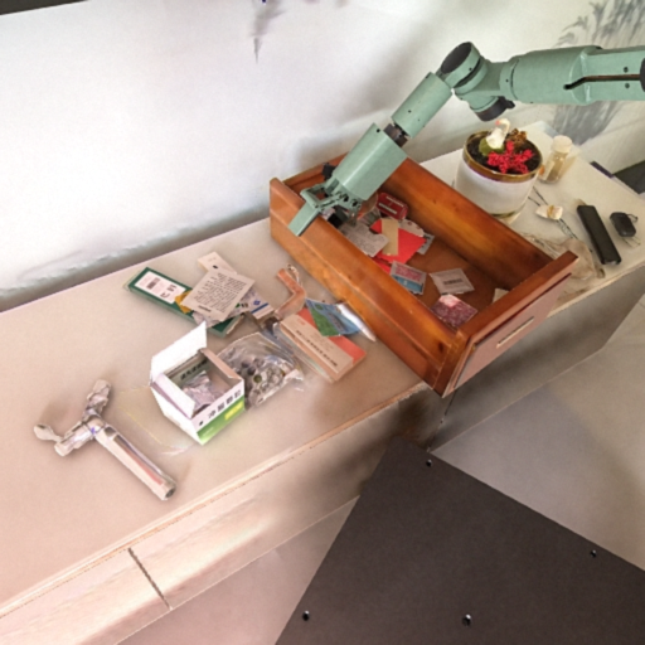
- How far is it from the wooden drawer near (x=519, y=268) over to the black remote control near (x=602, y=246)? Reply in plain English.
- 25.5 cm
- Which would the camera see as farther away: the chrome tap near (x=100, y=397) or the wooden drawer near (x=519, y=268)? Reply in plain English.
- The wooden drawer is the more distant one.
- Depth of the black remote control near (x=602, y=246) from the viewer? Reply in plain English.
- It's roughly 101.7 cm from the lens.
- Now find how far the chrome tap near (x=100, y=397) is from the surface at (x=481, y=512). Reply in plain English.
- About 53.1 cm, straight-line.
- Estimate how far from the lens the surface at (x=406, y=340) is. Reply in plain English.
- Somewhere near 81.0 cm.
- Give an estimate of the distance between the surface at (x=502, y=592) and the surface at (x=456, y=572). Reply in plain English.
- I'd say 5.6 cm.
- Note to self: check how much farther the surface at (x=290, y=352) is from the camera than the surface at (x=502, y=592). Reply in plain English.
- Around 17.2 cm, I think.
- distance camera the surface at (x=481, y=512)
Reply in plain English.
- It's 72.7 cm away.
